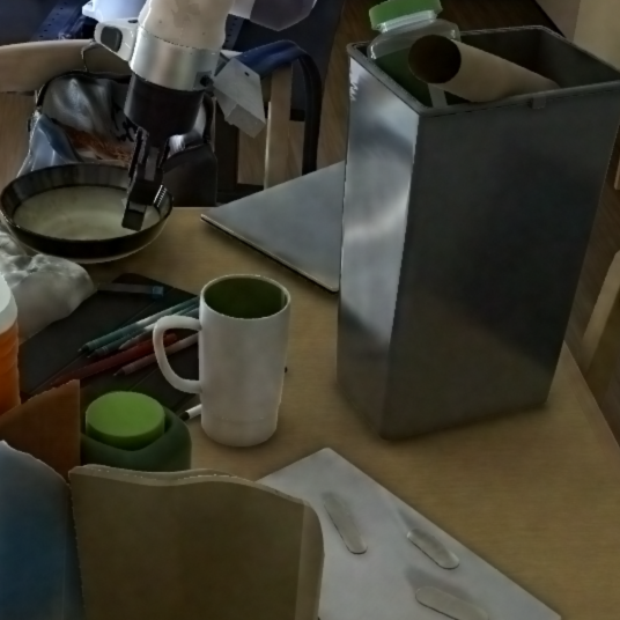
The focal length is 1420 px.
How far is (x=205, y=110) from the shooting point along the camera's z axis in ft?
6.171

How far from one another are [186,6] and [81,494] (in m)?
0.588

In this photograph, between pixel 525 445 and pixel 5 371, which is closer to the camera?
pixel 5 371

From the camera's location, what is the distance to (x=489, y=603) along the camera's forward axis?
118.4cm

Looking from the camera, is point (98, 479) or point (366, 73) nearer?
point (98, 479)

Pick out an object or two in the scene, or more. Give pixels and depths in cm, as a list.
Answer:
- brown paper bag [242, 617]: 100.0 cm
- blue package [23, 574]: 98.3 cm
- grey bin [481, 301]: 133.0 cm
- white mug [246, 383]: 131.2 cm

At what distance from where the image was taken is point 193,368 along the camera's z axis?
4.741ft

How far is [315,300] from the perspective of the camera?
1602mm

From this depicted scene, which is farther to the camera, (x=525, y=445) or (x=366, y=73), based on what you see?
(x=525, y=445)

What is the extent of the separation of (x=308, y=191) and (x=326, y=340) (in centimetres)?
31.9

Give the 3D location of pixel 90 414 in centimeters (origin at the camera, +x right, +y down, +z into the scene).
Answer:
(-16.5, 7.9, 106.7)

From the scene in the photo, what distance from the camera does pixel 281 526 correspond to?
0.951 meters

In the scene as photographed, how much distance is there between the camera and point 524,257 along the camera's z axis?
1324 mm

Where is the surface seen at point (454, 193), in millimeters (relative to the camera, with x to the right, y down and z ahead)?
(125, -101, 1240)

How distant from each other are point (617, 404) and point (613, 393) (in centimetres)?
3.7

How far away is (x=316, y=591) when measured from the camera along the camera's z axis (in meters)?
1.026

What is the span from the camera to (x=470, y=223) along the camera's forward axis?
49.95 inches

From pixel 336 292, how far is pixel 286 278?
75 millimetres
